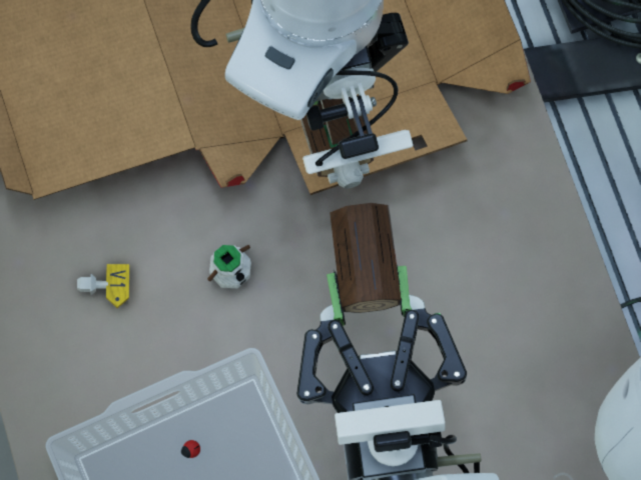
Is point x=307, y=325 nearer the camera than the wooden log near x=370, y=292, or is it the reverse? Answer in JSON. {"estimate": "wooden log near x=370, y=292"}
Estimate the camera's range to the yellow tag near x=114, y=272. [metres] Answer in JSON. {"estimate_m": 1.54}
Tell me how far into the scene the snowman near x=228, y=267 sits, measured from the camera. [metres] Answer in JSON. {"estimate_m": 1.49}
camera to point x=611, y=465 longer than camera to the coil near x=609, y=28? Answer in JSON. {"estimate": false}
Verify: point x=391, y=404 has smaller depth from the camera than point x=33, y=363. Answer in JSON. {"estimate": true}
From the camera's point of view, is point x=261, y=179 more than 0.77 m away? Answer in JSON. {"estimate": true}
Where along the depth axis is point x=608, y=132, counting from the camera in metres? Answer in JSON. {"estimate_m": 1.73}
